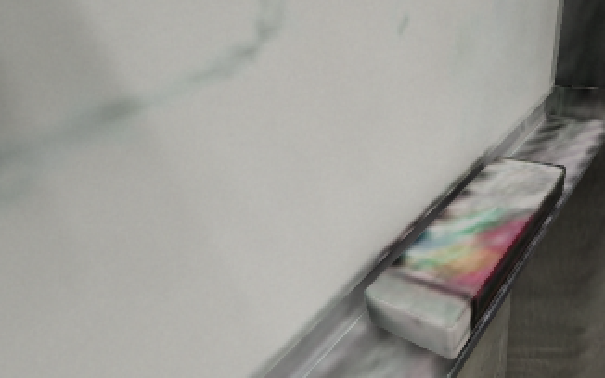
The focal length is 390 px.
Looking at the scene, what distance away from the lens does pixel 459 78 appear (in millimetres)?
206

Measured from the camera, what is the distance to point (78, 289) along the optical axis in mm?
103

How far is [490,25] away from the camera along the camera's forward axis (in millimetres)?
219

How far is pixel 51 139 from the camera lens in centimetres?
9.7

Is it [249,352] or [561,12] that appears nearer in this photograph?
[249,352]

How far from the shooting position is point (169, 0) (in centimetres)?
10.8

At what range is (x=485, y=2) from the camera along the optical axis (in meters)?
0.210

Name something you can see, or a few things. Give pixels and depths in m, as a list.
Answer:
- whiteboard eraser (496, 223): 0.182 m

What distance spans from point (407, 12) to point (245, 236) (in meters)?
0.112

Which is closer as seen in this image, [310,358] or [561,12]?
[310,358]

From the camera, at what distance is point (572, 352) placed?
1.375ft

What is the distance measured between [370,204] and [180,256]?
84 millimetres

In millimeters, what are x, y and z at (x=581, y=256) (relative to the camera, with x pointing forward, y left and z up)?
(360, -301, -71)

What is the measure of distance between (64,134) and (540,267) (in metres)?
0.460

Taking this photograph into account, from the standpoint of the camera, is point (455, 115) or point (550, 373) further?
point (550, 373)

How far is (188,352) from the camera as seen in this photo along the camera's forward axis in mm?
124

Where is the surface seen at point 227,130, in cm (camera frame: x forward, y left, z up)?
(12.2, 1.8, 1.5)

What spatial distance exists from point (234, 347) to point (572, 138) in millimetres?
299
